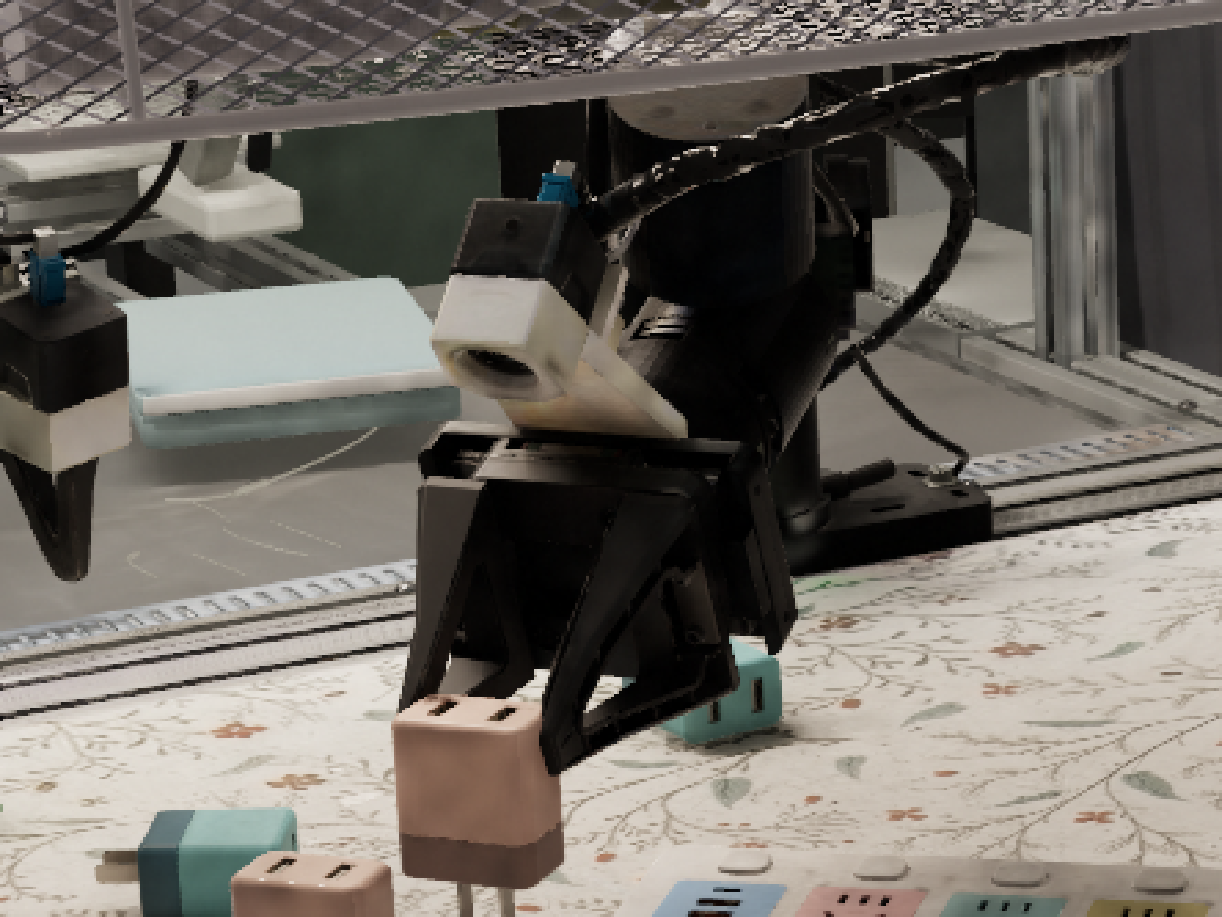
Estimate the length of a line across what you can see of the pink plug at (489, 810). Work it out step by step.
True size ≈ 4.4 cm
Edge pixels: (396, 817), (560, 805)
Size in the image = √((560 - 396)² + (817 - 805)²) = 164 px
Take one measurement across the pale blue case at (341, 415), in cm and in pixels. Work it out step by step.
True size ≈ 14.7 cm
Edge pixels: (135, 423), (461, 411)
Size in the image = √((461 - 135)² + (423 - 411)²) = 326 px
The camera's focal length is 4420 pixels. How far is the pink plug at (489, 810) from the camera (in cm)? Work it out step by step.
Depth = focal length × true size / size in the image = 4420 × 4.4 / 164 = 118.6 cm
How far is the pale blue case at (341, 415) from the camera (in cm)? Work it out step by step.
Depth = focal length × true size / size in the image = 4420 × 14.7 / 326 = 199.3 cm
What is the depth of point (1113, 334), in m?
2.072
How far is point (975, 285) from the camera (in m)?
2.217
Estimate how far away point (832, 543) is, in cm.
174.7
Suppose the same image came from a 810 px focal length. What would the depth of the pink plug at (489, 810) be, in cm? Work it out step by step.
Depth = focal length × true size / size in the image = 810 × 4.4 / 164 = 21.7 cm
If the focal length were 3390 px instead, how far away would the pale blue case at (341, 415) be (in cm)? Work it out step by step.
Depth = focal length × true size / size in the image = 3390 × 14.7 / 326 = 152.9 cm
